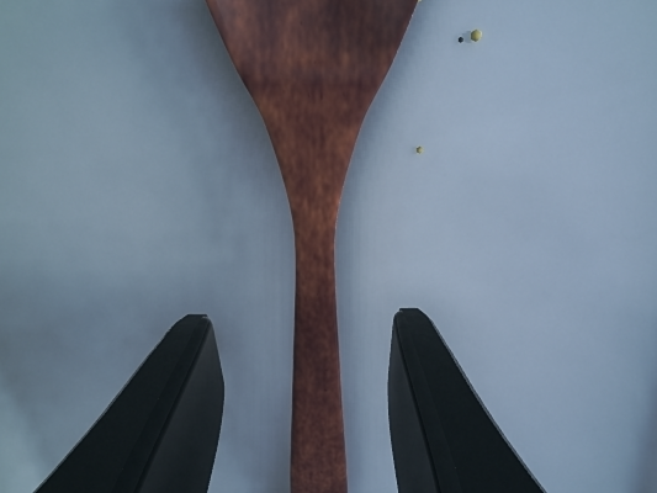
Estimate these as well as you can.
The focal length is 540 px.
[request] I want to know how far the surface at (573, 120) is from the camera.
[A] 106 millimeters
[B] 176 millimeters
[C] 39 millimeters
[D] 64 millimeters
[reply] A
[request] How far does the brown wooden spoon at pixel (328, 74) lie from the point of view of this shot?
[A] 141 millimeters
[B] 60 millimeters
[C] 92 millimeters
[D] 40 millimeters
[reply] C
[request] Estimate, in the real 3D scene, the distance from the surface at (573, 120) to the brown wooden spoon at pixel (328, 74).
[A] 139 millimeters
[B] 51 millimeters
[C] 31 millimeters
[D] 84 millimeters
[reply] B
[request] How far is the surface at (110, 457) from where the picture was taken?
[A] 102 millimeters
[B] 25 millimeters
[C] 64 millimeters
[D] 40 millimeters
[reply] C
[request] What is the true 3D distance from the surface at (24, 391) to the surface at (110, 457)?
[A] 193 millimeters
[B] 90 millimeters
[C] 413 millimeters
[reply] B
[request] The surface at (628, 134) and the surface at (20, 404): how much farther off is the second one?
[A] 47 millimeters
[B] 31 millimeters
[C] 71 millimeters
[reply] B
